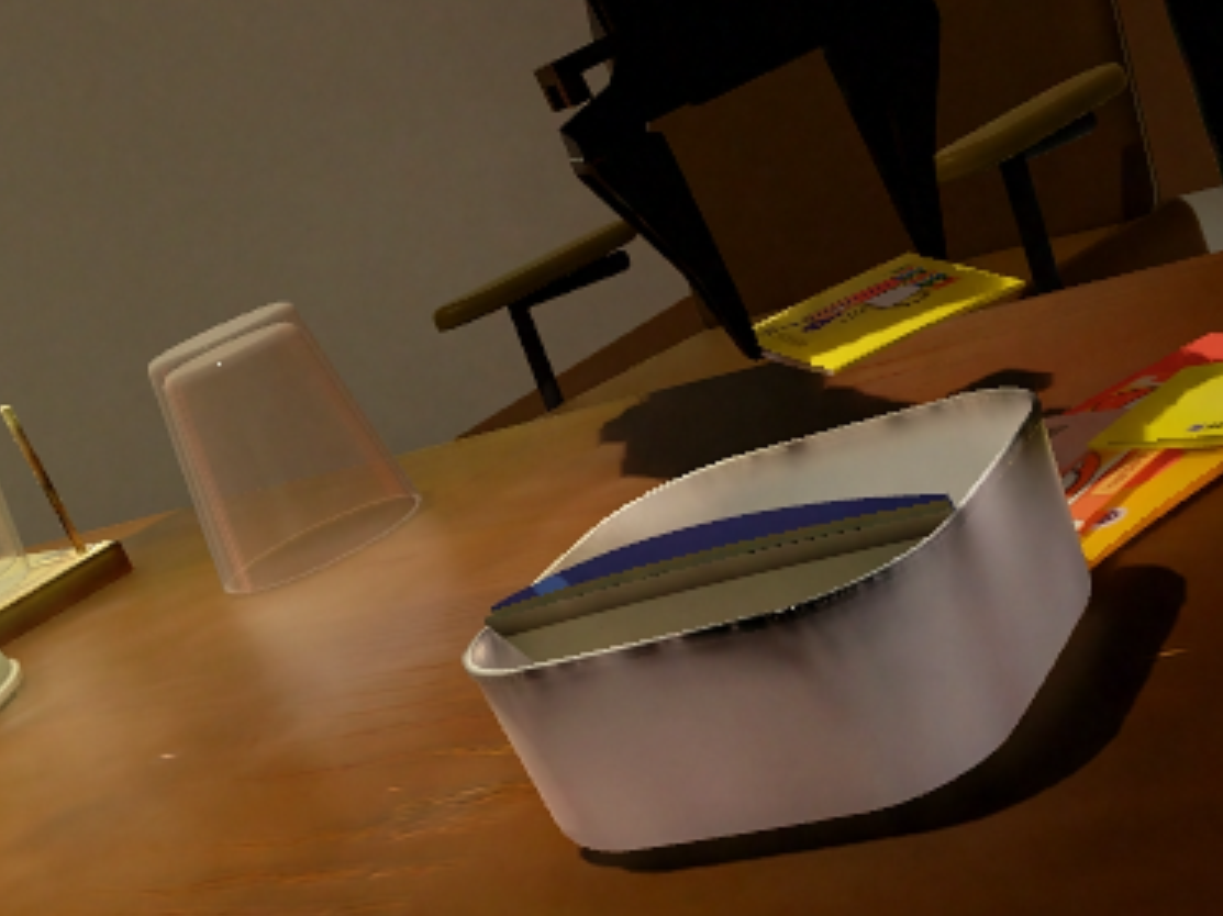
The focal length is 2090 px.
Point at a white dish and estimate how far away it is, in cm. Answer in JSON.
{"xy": [941, 654], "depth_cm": 42.4}
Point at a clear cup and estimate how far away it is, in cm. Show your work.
Pixel: (252, 469)
Endpoints: (214, 326), (332, 563)
Span in pixels = √((332 - 214)² + (563 - 326)²) = 265 px
Actual span ≈ 11.6 cm
Distance = focal length × actual span / span in pixels = 2090 × 11.6 / 265 = 91.5 cm
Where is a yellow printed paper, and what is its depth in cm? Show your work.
Pixel: (796, 337)
Endpoints: (773, 358), (971, 266)
Span in pixels = √((971 - 773)² + (358 - 266)²) = 218 px
Actual span ≈ 6.1 cm
Distance = focal length × actual span / span in pixels = 2090 × 6.1 / 218 = 58.5 cm
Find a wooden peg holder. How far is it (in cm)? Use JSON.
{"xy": [41, 598], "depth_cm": 103.1}
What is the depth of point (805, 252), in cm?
223.7
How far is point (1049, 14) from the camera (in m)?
1.981
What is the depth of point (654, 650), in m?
0.432
